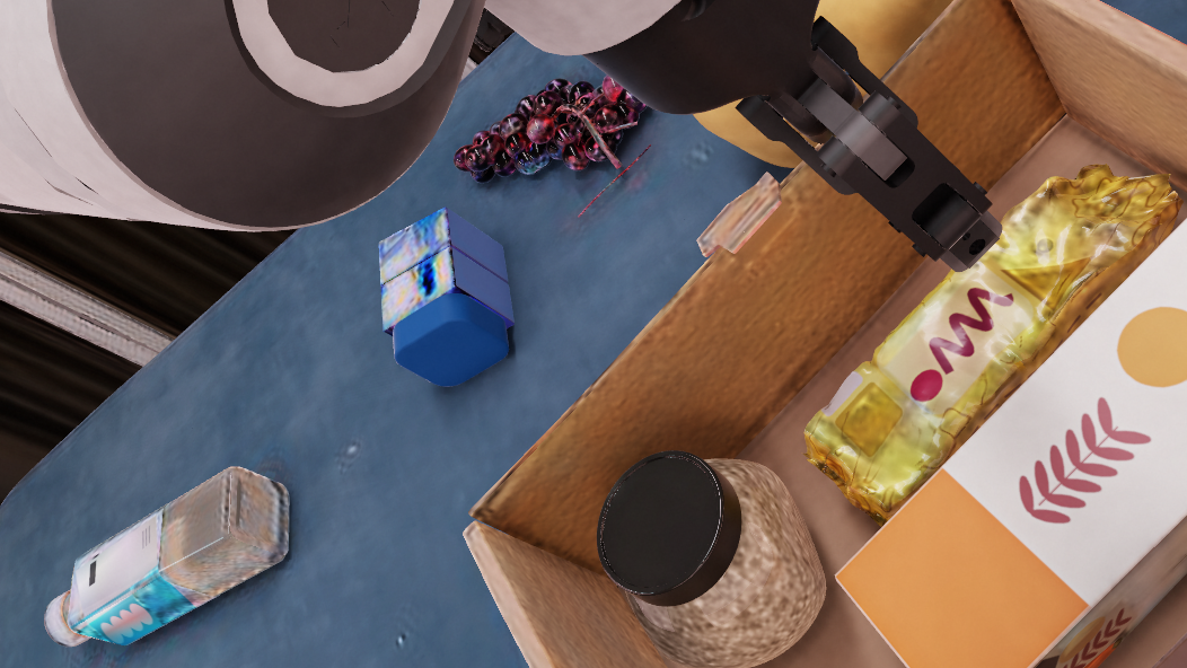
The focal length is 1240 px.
### How much jaw opening does the bottle at x=176, y=570 require?
Approximately 7.2 cm

### Along its longest axis, how long is the bottle at x=176, y=570?
Approximately 17.7 cm

